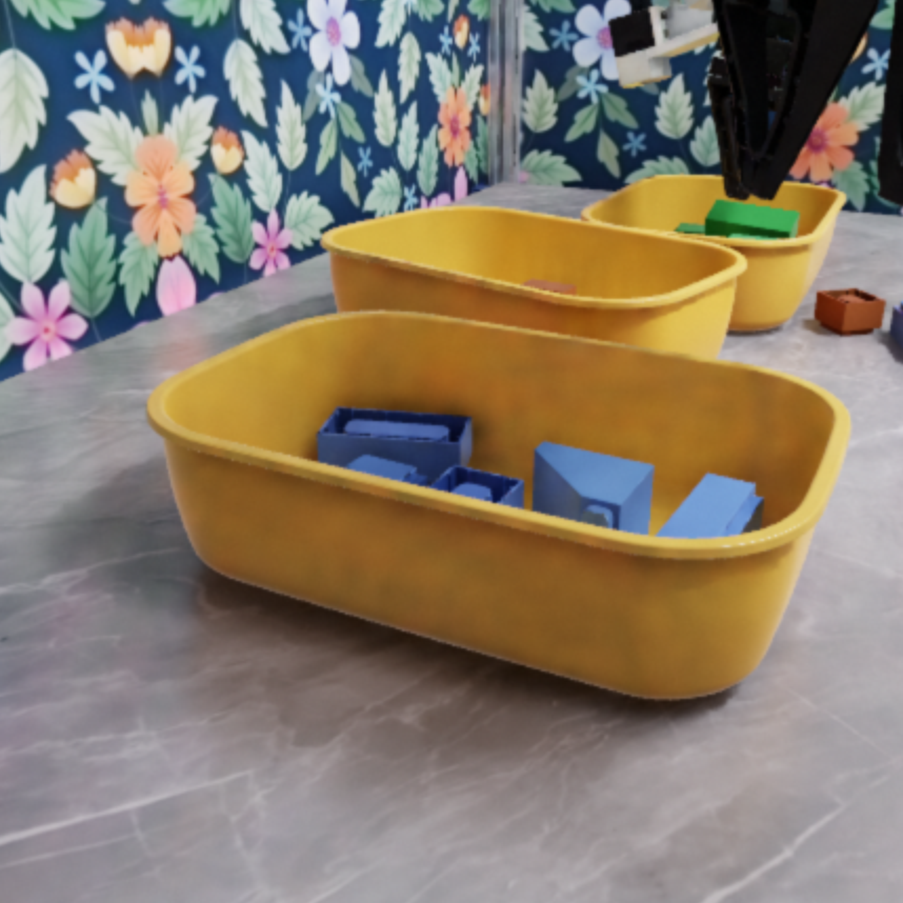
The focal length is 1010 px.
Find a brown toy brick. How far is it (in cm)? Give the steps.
Position in the image: (859, 306)
Edges: (814, 312), (884, 312)
Size in the image = 884 − 814 = 70 px
True size ≈ 4.4 cm
Distance = focal length × true size ÷ size in the image = 1010 × 4.4 ÷ 70 = 63.5 cm
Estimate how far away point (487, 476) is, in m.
0.411
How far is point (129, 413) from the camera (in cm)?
52.8
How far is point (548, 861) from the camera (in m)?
0.260
